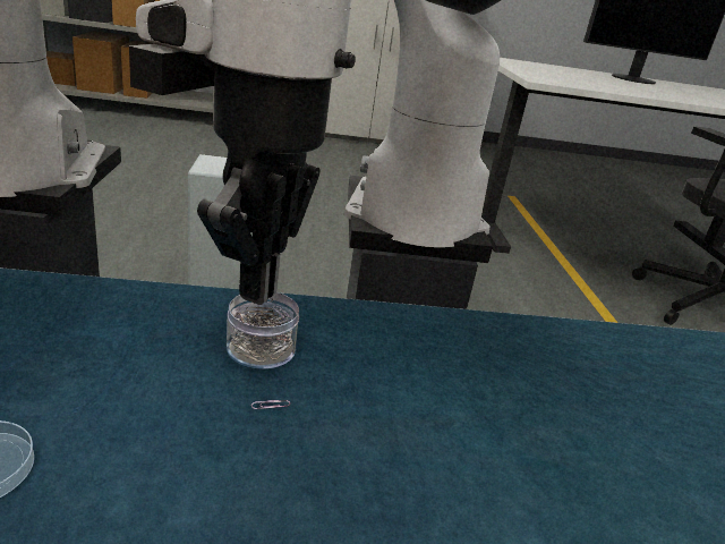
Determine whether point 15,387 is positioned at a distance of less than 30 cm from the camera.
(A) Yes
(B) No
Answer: (B)
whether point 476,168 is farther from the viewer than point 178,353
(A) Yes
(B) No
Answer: (A)
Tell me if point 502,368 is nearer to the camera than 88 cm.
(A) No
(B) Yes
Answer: (B)
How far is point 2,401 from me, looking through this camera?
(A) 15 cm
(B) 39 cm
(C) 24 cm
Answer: (B)
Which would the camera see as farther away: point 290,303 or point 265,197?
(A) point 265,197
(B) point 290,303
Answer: (B)
